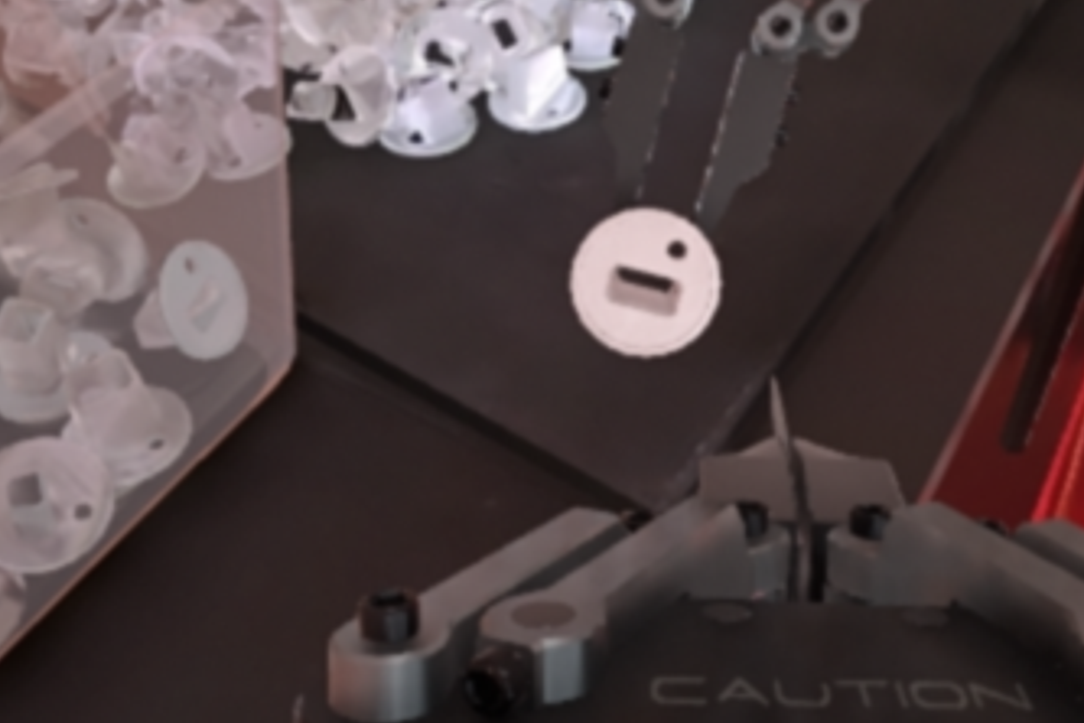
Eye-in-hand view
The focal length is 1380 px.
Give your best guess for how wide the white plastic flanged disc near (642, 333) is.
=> About 3.3 cm.
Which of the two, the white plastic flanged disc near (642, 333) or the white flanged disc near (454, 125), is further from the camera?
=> The white flanged disc.
